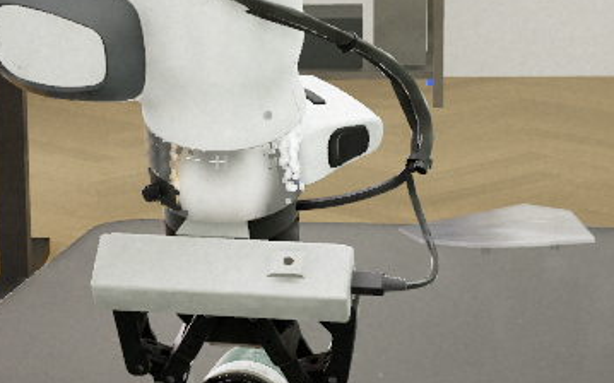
- lens-to-translucent flat sheet at pixel (543,228) distance: 7 ft
- lens-to-point at (358,123) distance: 4 ft
- lens-to-point at (199,158) distance: 4 ft
